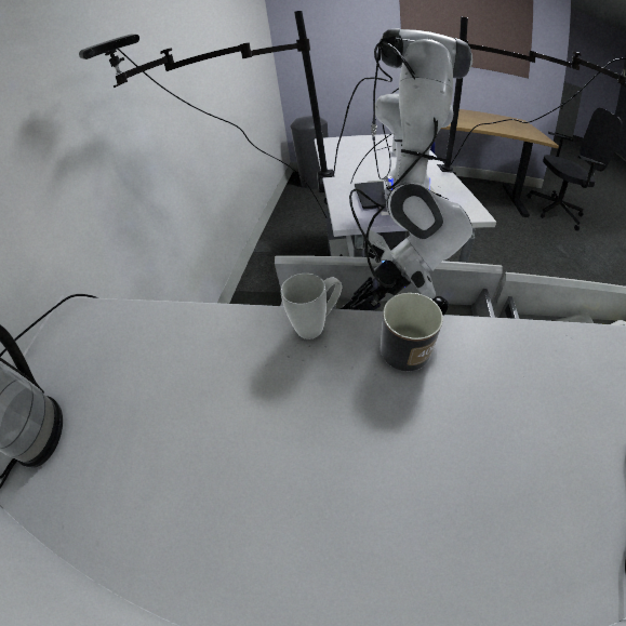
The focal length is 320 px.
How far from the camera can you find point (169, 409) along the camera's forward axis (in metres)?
0.48

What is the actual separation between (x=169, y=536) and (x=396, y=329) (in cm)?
48.9

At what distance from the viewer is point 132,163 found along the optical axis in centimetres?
96.5

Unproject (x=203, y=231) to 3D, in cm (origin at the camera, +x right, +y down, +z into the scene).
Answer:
(-56.7, -42.2, 155.9)

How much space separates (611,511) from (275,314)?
697 mm

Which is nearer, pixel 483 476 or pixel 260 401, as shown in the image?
pixel 483 476

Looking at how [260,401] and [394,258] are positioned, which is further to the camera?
[394,258]

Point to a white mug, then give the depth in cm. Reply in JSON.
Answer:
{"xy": [310, 310], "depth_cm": 48.3}

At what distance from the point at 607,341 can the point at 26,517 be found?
46.95 inches

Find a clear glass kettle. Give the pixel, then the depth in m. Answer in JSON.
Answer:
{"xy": [10, 393], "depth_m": 0.355}

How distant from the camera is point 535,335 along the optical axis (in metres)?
0.50

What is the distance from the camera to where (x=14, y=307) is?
22.41 inches

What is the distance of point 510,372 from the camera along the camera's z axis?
462 millimetres

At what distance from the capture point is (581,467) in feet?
1.08

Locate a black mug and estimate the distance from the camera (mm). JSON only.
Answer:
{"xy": [412, 311], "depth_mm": 507}

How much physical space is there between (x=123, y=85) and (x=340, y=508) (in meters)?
1.37

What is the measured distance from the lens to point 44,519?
1.104 ft

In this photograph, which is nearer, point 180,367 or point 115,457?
point 115,457

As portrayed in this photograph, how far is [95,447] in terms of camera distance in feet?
1.44

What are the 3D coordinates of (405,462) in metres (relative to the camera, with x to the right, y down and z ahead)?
(0.129, 0.206, 0.396)
